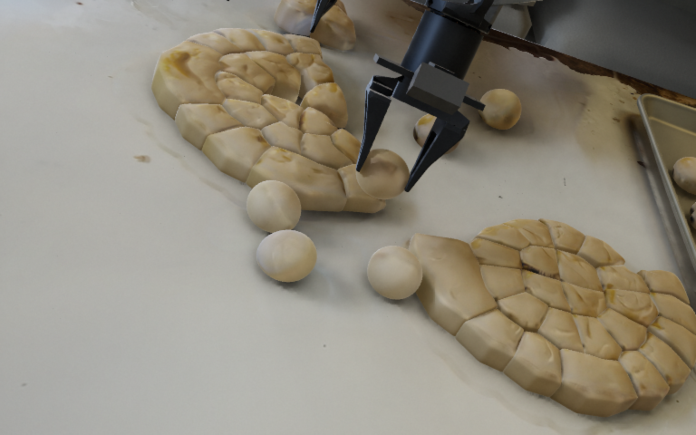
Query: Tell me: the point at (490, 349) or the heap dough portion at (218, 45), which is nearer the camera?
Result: point at (490, 349)
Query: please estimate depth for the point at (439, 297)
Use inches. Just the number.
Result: 38.7
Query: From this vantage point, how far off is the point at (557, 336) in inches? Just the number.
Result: 39.3
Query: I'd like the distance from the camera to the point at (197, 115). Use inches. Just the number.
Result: 40.9
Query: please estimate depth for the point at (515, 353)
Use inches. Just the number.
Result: 38.1
